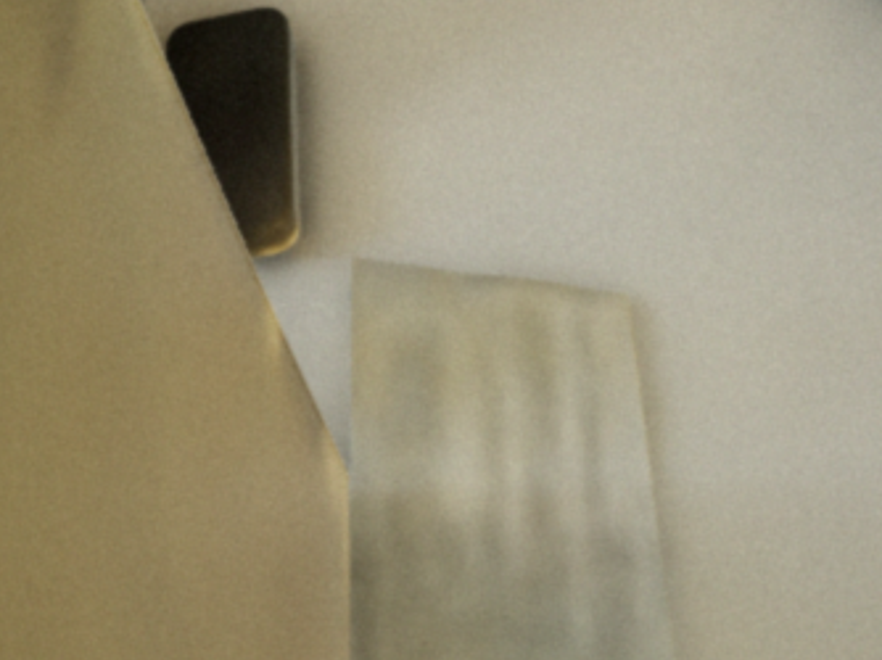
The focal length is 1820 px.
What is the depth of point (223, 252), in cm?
33.2
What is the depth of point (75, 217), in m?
0.247
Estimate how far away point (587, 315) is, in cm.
45.8
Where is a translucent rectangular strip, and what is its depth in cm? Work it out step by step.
Location: (487, 592)
Endpoints: (351, 519), (657, 518)
Size in the image = sqrt((657 - 351)**2 + (519 - 518)**2) = 306 px
True size ~ 7.2 cm
Distance from the camera = focal length * true size / size in the image = 1820 * 7.2 / 306 = 42.8 cm
